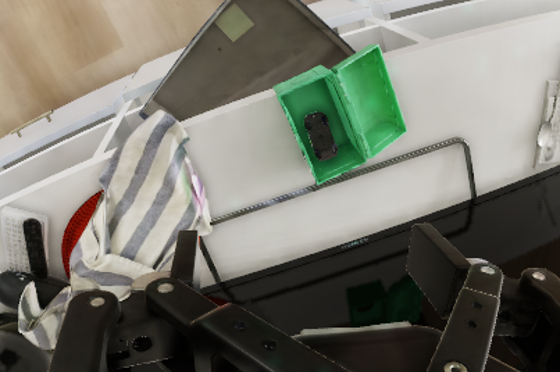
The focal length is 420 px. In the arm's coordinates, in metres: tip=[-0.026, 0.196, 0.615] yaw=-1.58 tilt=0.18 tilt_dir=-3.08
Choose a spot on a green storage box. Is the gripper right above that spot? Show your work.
Green storage box: at (367, 111)
Spot straight below the gripper: (236, 26)
Error right in the image: about 0.176 m
Error up in the image: about -0.085 m
Image right, in the arm's axes = (cos(yaw), sin(yaw)) = (cos(-1.58), sin(-1.58)) = (-0.009, -1.000)
Image up, in the arm's axes = (-sin(yaw), cos(yaw)) = (1.000, -0.009)
Move = error right * image right + error up * image up = 0.176 * (-0.009, -1.000) + (-0.085) * (1.000, -0.009) = (-0.087, -0.175) m
New position = tip + move = (-0.026, 0.196) + (-0.087, -0.175) = (-0.113, 0.021) m
Distance to move = sqrt((-0.087)^2 + (-0.175)^2) = 0.195 m
Lined up (within 0.02 m)? 0.195 >= 0.02, so no
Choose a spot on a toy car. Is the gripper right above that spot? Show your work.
Toy car: at (314, 120)
Spot straight below the gripper: (236, 26)
Error right in the image: about 0.097 m
Error up in the image: about -0.096 m
Image right, in the arm's axes = (cos(yaw), sin(yaw)) = (cos(-1.58), sin(-1.58)) = (-0.009, -1.000)
Image up, in the arm's axes = (-sin(yaw), cos(yaw)) = (1.000, -0.009)
Move = error right * image right + error up * image up = 0.097 * (-0.009, -1.000) + (-0.096) * (1.000, -0.009) = (-0.097, -0.096) m
New position = tip + move = (-0.026, 0.196) + (-0.097, -0.096) = (-0.123, 0.100) m
Distance to move = sqrt((-0.097)^2 + (-0.096)^2) = 0.136 m
Lined up (within 0.02 m)? 0.136 >= 0.02, so no
